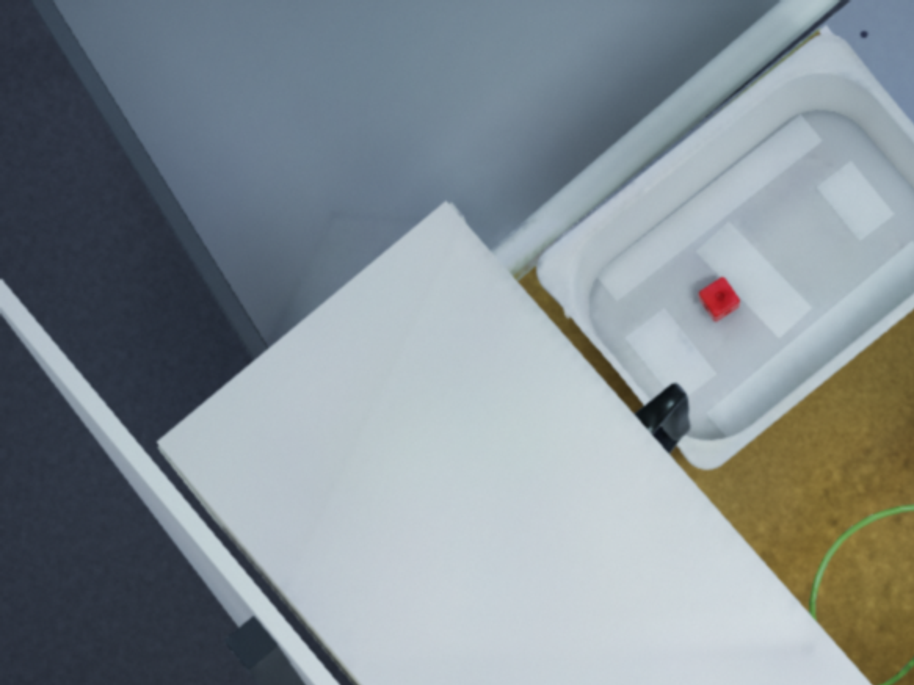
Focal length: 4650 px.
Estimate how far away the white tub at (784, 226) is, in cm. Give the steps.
Actual size ≈ 29.3 cm
Opposite edges: (681, 142), (854, 355)
Size in pixels = √((854 − 681)² + (355 − 142)²) = 274 px
Distance = focal length × actual size ÷ size in pixels = 4650 × 29.3 ÷ 274 = 497.2 cm
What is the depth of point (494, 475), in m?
4.335
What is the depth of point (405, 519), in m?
4.332
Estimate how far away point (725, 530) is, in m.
4.315
